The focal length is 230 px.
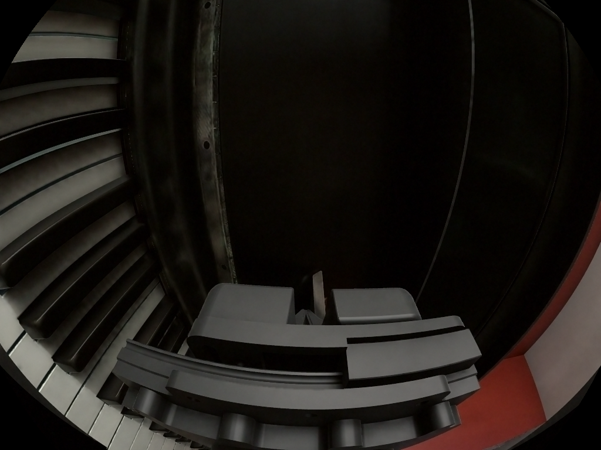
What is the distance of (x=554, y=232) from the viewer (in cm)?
20.9

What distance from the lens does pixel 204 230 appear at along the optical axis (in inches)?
5.23

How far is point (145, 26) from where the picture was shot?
6.6 cm

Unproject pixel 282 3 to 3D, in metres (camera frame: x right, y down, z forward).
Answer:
(-0.009, -0.109, 0.075)

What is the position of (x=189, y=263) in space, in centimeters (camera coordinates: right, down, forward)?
(-7.0, 2.4, 13.3)

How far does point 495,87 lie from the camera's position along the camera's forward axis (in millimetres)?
164

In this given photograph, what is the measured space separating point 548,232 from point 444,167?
0.291 meters

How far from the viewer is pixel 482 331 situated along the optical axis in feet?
1.073

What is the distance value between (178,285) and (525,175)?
414 mm

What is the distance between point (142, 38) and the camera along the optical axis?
0.069 m

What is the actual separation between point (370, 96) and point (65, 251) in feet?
0.635

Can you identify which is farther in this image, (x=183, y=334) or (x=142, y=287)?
(x=183, y=334)

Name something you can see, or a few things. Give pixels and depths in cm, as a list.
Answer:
- piano [541, 293]: 24.0 cm

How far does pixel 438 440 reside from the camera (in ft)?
2.058

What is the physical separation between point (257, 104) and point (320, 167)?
0.050 meters

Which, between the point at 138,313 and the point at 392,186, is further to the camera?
the point at 392,186

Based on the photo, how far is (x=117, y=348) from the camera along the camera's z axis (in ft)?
0.309
